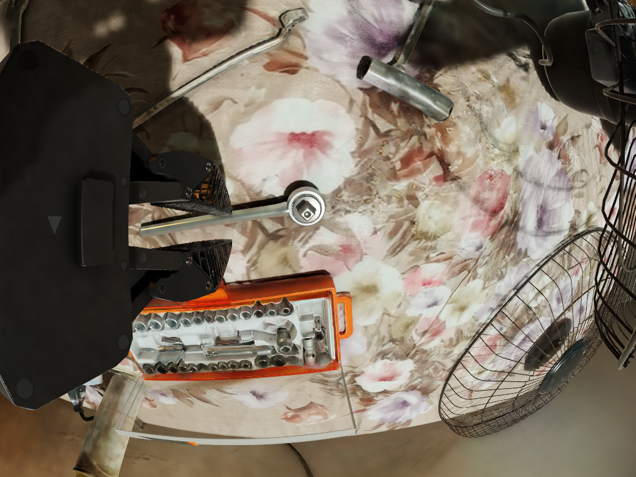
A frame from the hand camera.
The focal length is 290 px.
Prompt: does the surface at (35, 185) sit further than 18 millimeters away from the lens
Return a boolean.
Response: True

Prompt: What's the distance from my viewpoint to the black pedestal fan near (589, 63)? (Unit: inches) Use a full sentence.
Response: The camera sees the black pedestal fan near (589, 63) at a depth of 5.4 inches.

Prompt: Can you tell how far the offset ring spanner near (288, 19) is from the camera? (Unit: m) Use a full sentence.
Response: Relative to the camera, the offset ring spanner near (288, 19) sits at a depth of 0.169 meters.

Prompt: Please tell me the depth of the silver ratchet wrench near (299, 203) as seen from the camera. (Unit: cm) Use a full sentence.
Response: The distance from the camera to the silver ratchet wrench near (299, 203) is 22.4 centimeters.

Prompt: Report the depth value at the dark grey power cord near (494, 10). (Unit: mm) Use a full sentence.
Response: From the lens, the dark grey power cord near (494, 10) is about 117 millimeters away.

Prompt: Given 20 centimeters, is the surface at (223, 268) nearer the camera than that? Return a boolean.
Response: True

